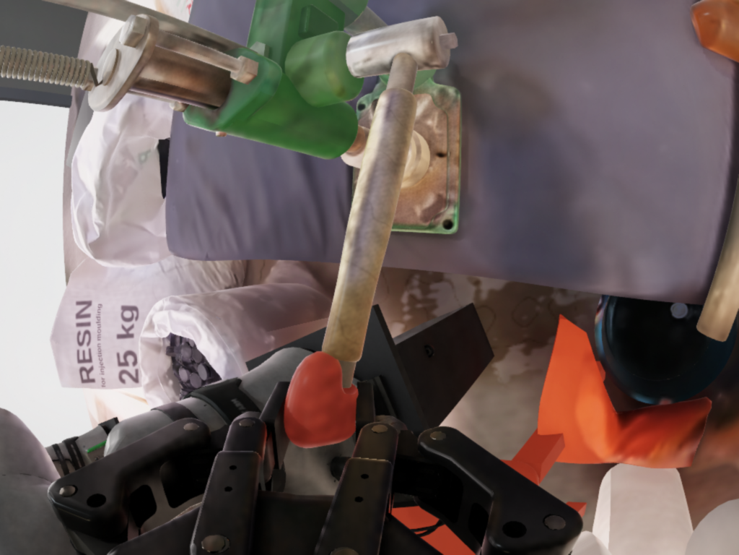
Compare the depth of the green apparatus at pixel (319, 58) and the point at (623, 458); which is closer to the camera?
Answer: the green apparatus at pixel (319, 58)
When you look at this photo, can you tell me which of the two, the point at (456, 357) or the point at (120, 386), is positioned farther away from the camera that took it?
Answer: the point at (120, 386)
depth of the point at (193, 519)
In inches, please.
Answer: about 2.7 inches
